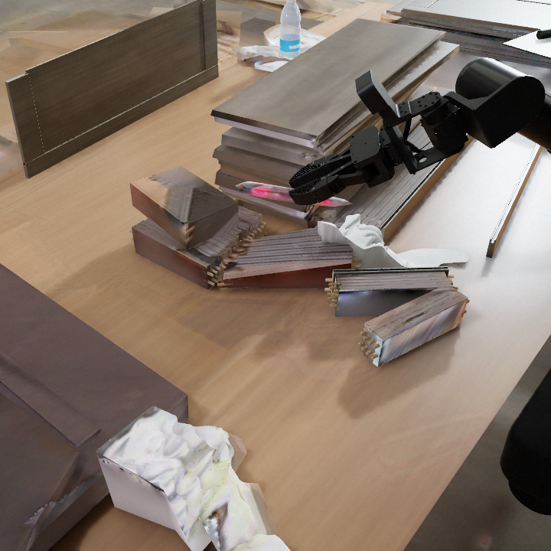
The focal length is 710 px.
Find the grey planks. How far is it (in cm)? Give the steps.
Pixel: (308, 262)
Edge pixels: (230, 259), (355, 257)
Size in pixels = √((355 − 230)² + (259 − 257)²) = 125 px
Physical size ≈ 23.5 cm
Distance from the camera = focal length × physical size ÷ size in pixels = 710 × 23.5 ÷ 125 = 133.5 cm
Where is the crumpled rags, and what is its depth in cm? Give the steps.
Pixel: (213, 507)
Edge pixels: (152, 406), (206, 545)
Size in pixels = √((206 − 152)² + (545 − 406)²) = 149 px
Physical size ≈ 19.2 cm
Distance from the camera = focal length × physical size ÷ size in pixels = 710 × 19.2 ÷ 149 = 91.5 cm
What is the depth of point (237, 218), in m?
1.400
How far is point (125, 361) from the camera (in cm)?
112.6
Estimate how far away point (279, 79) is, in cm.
153.7
